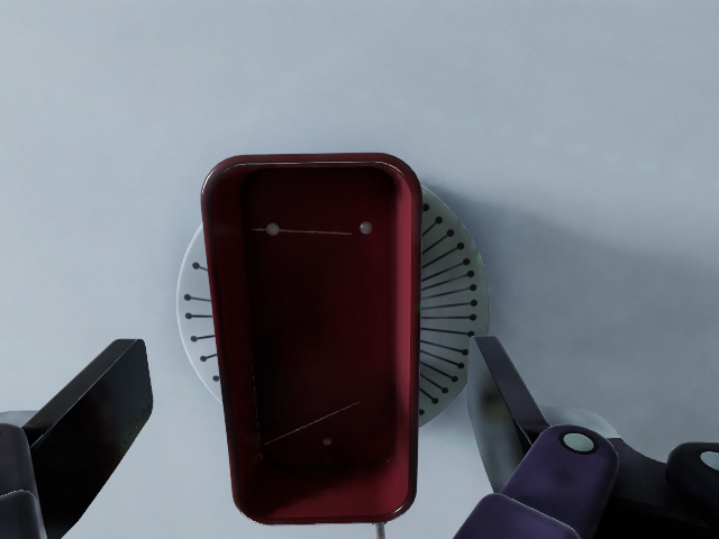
1. Is the point at 555,76 farther from the camera than the red toy cart @ 334,302, or is it the other way around?
the point at 555,76
2. The point at 156,353: more than 20 in from the lens or not? (yes/no)
no
3. What depth would a depth sensor at the camera report for the point at 681,496?
2.7 in
4. Let me know the depth of the point at 424,198.
5.9 in
5. Distance of the point at 700,304 from the lens?
7.7 in
6. Check: the point at 97,89 nearer than 3 in to camera? (yes/no)
no
